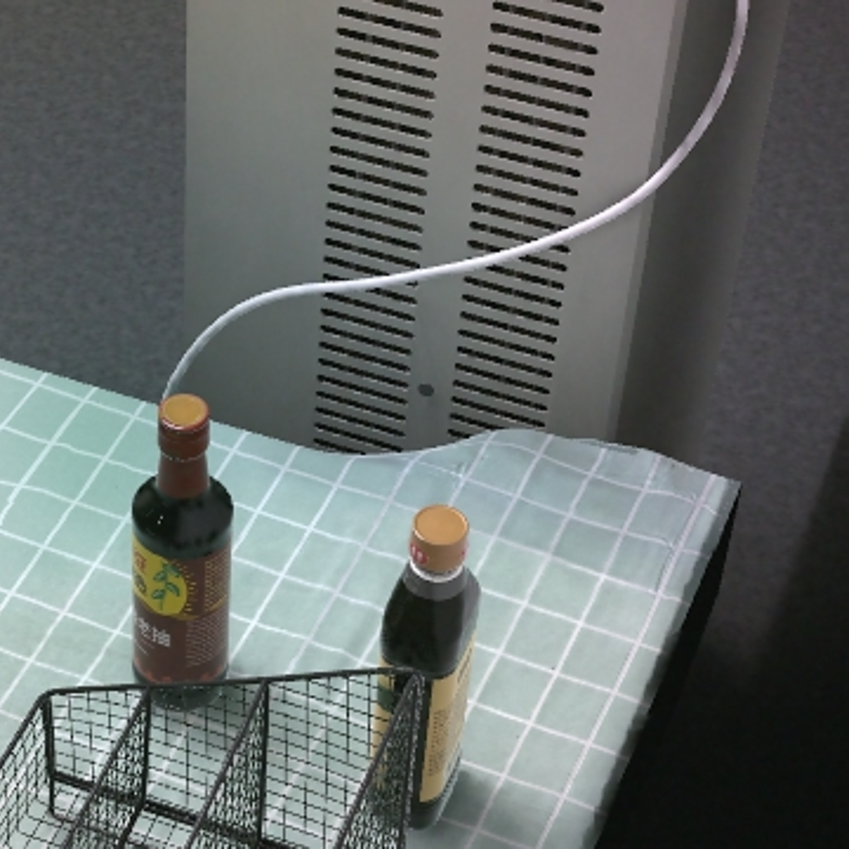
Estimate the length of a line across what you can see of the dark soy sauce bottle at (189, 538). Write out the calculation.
True size ≈ 6.2 cm
Edge pixels: (132, 538), (233, 538)
Size in pixels = 233 - 132 = 101 px
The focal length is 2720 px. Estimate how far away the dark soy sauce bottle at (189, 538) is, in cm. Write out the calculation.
Distance = focal length * true size / size in pixels = 2720 * 6.2 / 101 = 167.0 cm
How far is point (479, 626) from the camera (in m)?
1.81
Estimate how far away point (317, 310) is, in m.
2.01
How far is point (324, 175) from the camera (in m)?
1.92
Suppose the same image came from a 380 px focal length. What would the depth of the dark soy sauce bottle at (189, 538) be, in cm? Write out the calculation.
Distance = focal length * true size / size in pixels = 380 * 6.2 / 101 = 23.3 cm
